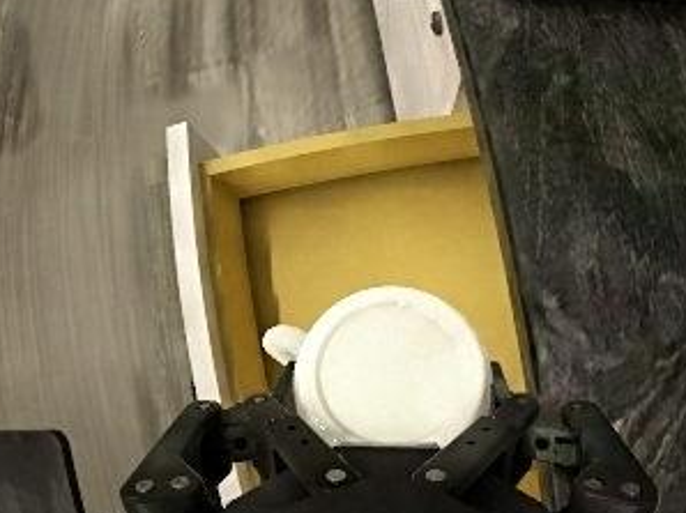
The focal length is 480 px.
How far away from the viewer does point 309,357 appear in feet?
0.568

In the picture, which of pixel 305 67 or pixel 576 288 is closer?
pixel 576 288

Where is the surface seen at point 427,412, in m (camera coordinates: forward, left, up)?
(0.159, -0.029, -0.054)

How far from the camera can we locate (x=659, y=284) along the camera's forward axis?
269 millimetres

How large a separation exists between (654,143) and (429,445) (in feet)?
0.920

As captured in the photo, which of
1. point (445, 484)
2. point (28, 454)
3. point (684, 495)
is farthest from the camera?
point (28, 454)

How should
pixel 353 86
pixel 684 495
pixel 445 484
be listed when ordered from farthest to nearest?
pixel 353 86 → pixel 684 495 → pixel 445 484

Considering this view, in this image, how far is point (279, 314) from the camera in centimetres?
44.6

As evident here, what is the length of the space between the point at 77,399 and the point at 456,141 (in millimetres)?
1288

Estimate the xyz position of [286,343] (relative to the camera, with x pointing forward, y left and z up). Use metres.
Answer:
(0.199, 0.024, -0.036)

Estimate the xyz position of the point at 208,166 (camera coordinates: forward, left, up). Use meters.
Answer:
(0.389, 0.113, 0.076)

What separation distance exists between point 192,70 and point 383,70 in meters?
0.554

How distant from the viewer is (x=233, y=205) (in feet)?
1.458

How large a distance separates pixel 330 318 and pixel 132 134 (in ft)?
4.368

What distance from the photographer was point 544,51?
299mm

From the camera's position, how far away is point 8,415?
4.032ft

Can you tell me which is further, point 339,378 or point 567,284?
point 567,284

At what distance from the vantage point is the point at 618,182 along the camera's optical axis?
0.281 metres

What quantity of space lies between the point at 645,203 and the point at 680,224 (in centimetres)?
3.1

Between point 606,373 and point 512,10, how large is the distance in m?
0.264

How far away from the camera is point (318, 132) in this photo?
123.2 centimetres

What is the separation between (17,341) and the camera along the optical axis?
4.117ft

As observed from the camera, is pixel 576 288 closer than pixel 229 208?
Yes
